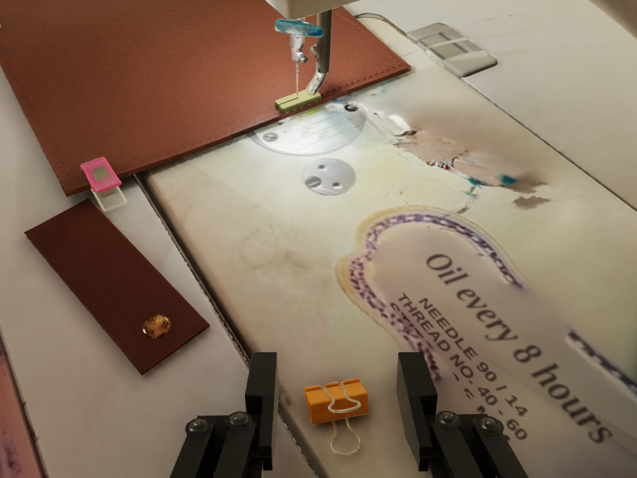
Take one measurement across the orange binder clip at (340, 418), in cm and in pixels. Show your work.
True size ≈ 2.4 cm
Endpoints: (334, 382), (347, 455)
Size in pixels = √((347 − 334)² + (455 − 382)²) = 74 px
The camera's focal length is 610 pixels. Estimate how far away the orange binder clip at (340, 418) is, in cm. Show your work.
Distance = focal length × true size / size in pixels = 610 × 2.4 / 74 = 19.8 cm
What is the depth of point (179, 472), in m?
0.140
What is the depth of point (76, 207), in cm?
26.4
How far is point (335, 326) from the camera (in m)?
0.225
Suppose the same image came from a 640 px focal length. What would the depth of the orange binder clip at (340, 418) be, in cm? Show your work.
Distance = focal length × true size / size in pixels = 640 × 2.4 / 74 = 20.8 cm
